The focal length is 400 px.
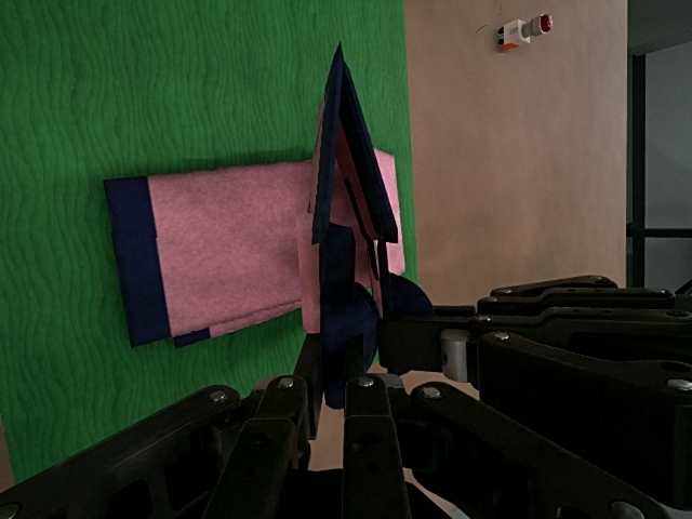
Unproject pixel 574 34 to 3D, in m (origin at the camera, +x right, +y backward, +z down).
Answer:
(0.495, -0.868, -0.488)

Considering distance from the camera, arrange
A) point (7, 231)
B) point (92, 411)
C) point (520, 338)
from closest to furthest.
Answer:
1. point (520, 338)
2. point (7, 231)
3. point (92, 411)

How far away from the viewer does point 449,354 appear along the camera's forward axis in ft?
0.479

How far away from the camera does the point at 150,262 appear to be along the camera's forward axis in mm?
260

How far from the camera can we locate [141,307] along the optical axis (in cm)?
25.8

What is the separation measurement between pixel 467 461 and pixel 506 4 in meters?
0.793

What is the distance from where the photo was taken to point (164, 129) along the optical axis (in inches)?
10.59

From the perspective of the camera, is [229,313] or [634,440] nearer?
[634,440]

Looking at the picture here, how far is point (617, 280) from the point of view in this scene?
45.31 inches

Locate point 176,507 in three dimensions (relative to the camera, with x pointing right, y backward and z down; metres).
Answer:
(-0.043, -0.103, 0.063)

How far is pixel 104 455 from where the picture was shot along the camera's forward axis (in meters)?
0.090

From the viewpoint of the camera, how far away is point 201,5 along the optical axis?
280 mm

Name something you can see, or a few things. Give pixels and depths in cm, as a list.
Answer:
- jogging trousers (315, 222): 17.4 cm
- red button switch (516, 38): 64.4 cm

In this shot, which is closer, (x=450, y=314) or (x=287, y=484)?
(x=287, y=484)

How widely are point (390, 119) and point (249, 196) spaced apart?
0.606 feet

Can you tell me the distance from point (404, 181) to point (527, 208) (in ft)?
1.474

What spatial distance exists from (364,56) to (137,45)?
0.667 feet

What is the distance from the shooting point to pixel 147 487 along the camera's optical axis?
0.095 metres
